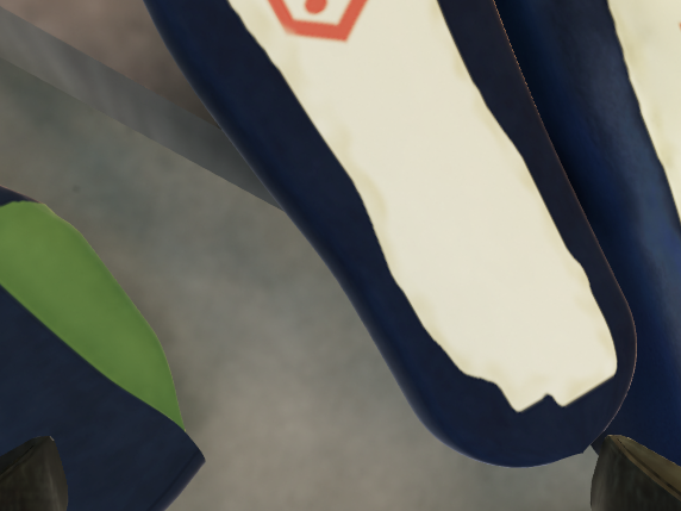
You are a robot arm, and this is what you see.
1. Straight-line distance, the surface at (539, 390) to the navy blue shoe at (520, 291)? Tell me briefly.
approx 26mm
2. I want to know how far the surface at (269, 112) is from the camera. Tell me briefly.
Approximately 145mm.
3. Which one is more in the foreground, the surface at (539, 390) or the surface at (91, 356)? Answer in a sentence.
The surface at (539, 390) is the nearer one.
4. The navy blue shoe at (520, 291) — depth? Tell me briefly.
Close to 153mm.
